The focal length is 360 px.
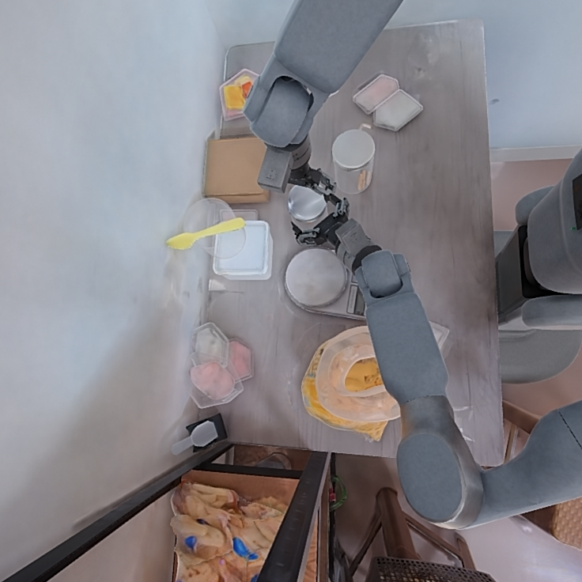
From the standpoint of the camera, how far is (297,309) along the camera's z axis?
0.885 meters

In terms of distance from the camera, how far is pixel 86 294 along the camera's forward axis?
0.533 m

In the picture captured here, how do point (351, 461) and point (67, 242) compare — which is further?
point (351, 461)

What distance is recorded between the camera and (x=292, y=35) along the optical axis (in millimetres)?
424

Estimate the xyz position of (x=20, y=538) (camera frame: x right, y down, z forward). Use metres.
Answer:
(-0.319, 0.292, 0.428)

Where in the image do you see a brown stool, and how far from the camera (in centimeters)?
[400, 549], 106.3 centimeters

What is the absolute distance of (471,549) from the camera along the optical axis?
136.5cm

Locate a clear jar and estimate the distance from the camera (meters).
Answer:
[357, 178], 0.830 meters

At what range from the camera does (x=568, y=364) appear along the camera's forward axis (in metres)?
1.218

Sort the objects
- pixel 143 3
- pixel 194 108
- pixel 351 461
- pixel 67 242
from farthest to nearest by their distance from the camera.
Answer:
pixel 351 461 → pixel 194 108 → pixel 143 3 → pixel 67 242

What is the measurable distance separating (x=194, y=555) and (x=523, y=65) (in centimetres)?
151.0

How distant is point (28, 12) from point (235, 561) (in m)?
0.855

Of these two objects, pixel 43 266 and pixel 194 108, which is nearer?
pixel 43 266

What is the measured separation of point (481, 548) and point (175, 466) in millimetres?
1270

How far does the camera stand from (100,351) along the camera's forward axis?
22.17 inches

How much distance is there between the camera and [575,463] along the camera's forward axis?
374 millimetres

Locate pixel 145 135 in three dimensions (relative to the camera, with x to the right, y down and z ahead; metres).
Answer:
(-0.271, -0.290, 0.682)

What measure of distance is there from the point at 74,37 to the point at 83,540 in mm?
670

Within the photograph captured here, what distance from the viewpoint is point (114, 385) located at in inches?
23.42
